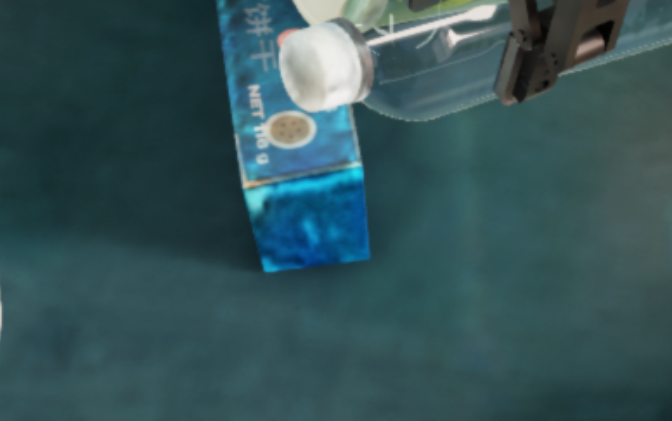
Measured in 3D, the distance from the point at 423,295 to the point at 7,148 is 0.7 ft.
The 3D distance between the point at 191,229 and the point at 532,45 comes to 0.8 ft.
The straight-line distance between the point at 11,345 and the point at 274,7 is 0.6 ft.
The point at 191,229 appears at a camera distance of 5.7 ft.
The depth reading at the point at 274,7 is 5.8 ft.
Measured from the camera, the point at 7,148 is 5.9 ft away.
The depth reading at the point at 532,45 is 5.1 ft.
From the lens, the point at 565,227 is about 5.6 ft away.
